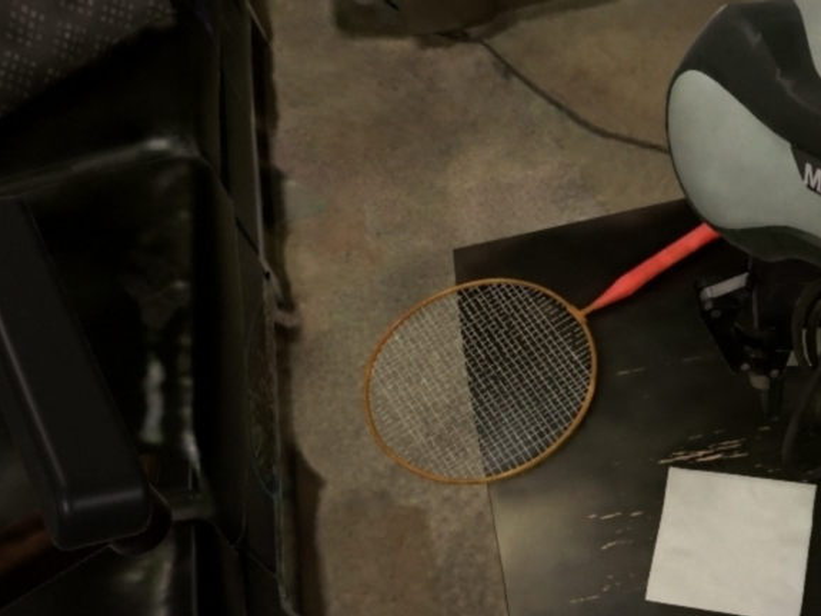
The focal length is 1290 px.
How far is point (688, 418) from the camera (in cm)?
152.7
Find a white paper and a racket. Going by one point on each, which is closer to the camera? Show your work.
White paper: at (754, 560), depth ≈ 141.4 cm
Racket: at (683, 249), depth ≈ 163.0 cm
Comparison: 141.4 < 163.0
Closer to the camera: white paper
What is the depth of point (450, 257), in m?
2.203
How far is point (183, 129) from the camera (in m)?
1.928
